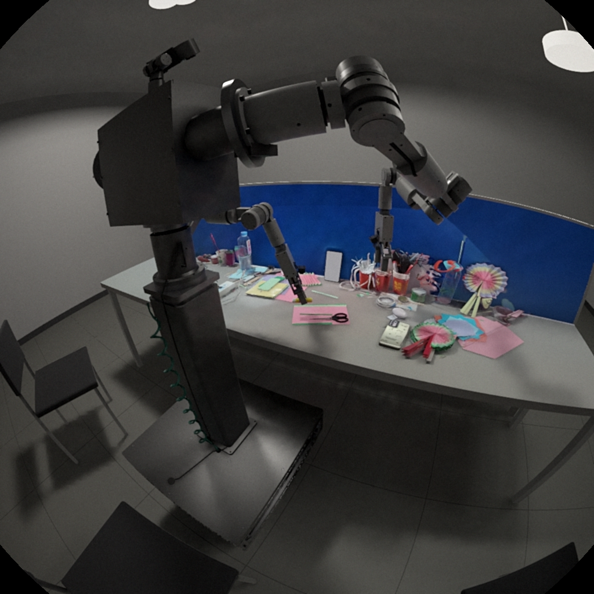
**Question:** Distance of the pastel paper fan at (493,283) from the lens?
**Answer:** 907 mm.

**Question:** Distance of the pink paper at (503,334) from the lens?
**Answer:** 794 mm.

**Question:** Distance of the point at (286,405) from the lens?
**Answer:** 1001 mm.

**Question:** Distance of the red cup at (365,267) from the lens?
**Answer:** 1182 mm.

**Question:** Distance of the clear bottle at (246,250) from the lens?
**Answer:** 1360 mm.

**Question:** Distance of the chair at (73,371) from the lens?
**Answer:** 1071 mm.

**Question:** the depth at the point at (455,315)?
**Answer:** 933 mm.

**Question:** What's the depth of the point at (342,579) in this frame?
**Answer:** 605 mm.

